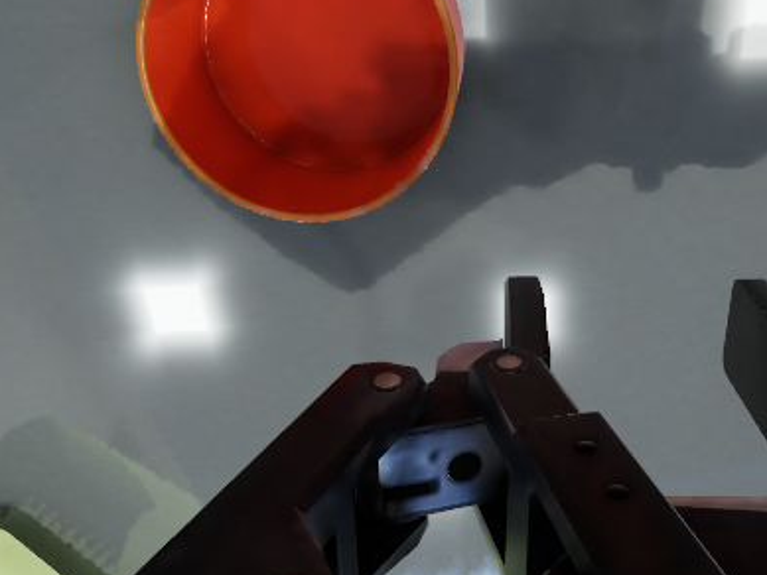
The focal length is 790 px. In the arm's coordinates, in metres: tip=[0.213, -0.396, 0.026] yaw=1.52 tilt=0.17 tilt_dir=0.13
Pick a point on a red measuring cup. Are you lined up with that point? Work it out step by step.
Red measuring cup: at (255, 56)
Where the gripper would land: (583, 169)
Gap right in the image: about -0.091 m
Gap up in the image: about 0.034 m
Image right, in the arm's axes = (cos(yaw), sin(yaw)) = (cos(1.52), sin(1.52)) = (0.051, 0.999)
Image up, in the arm's axes = (-sin(yaw), cos(yaw)) = (-0.999, 0.051)
Move = gap right * image right + gap up * image up = -0.091 * (0.051, 0.999) + 0.034 * (-0.999, 0.051) = (-0.039, -0.089) m
Goal = tip + move = (0.213, -0.396) + (-0.039, -0.089) = (0.174, -0.485) m
Distance to move = sqrt((-0.039)^2 + (-0.089)^2) = 0.097 m
Lined up (within 0.02 m)? 0.097 >= 0.02, so no
